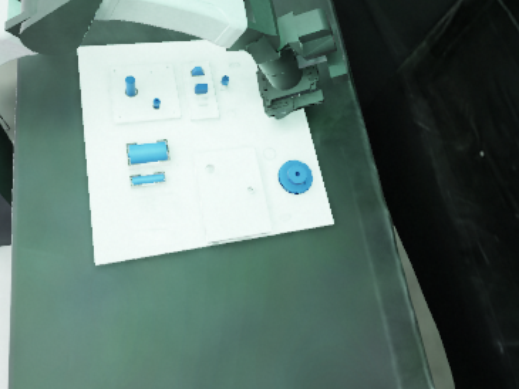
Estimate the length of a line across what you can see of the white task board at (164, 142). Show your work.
Real size: about 38.2 cm
Edges: (86, 156), (305, 118)
Apparent size = sqrt((305 - 86)^2 + (156 - 118)^2) = 222 px
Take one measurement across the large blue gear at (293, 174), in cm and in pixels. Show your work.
Real size: about 6.2 cm
Edges: (283, 164), (308, 189)
Apparent size = sqrt((308 - 283)^2 + (189 - 164)^2) = 35 px
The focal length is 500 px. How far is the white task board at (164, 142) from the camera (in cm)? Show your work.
Depth = focal length * real size / apparent size = 500 * 38.2 / 222 = 86.0 cm
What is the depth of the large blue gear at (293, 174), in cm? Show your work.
Depth = focal length * real size / apparent size = 500 * 6.2 / 35 = 88.6 cm
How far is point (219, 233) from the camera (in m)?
0.79
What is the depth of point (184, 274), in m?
0.77
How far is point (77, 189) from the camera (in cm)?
78.3
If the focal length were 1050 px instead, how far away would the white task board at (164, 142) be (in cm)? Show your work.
Depth = focal length * real size / apparent size = 1050 * 38.2 / 222 = 180.7 cm
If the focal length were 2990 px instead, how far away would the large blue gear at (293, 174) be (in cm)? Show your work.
Depth = focal length * real size / apparent size = 2990 * 6.2 / 35 = 529.7 cm
